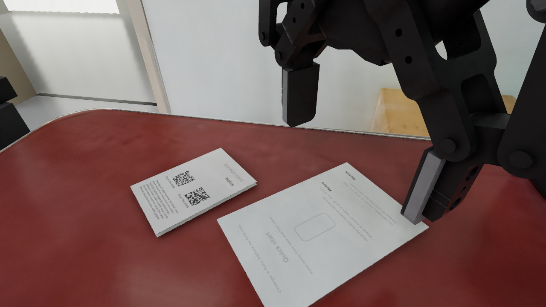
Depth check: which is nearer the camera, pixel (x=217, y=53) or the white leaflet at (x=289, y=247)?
the white leaflet at (x=289, y=247)
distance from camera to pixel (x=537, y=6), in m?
0.064 m
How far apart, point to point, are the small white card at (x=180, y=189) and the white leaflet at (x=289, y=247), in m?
0.084 m
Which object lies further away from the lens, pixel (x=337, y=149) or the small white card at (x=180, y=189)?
pixel (x=337, y=149)
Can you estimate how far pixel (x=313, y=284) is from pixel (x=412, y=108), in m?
1.159 m
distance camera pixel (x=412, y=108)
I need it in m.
1.141 m
